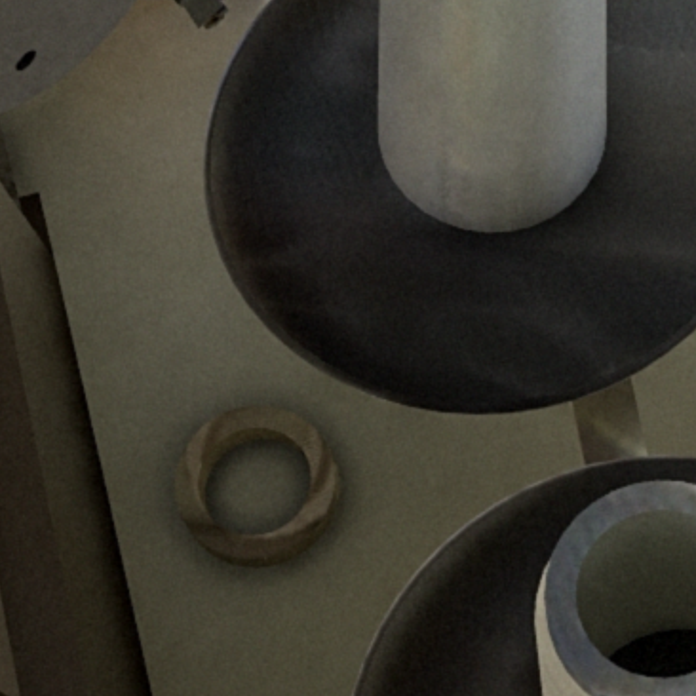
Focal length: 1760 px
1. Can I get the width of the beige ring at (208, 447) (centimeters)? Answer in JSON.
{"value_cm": 5.6}
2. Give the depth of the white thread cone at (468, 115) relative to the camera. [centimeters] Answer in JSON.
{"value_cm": 33.8}
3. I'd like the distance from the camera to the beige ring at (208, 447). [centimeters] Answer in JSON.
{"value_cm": 61.7}
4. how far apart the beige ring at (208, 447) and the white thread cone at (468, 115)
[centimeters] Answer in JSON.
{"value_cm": 30.3}
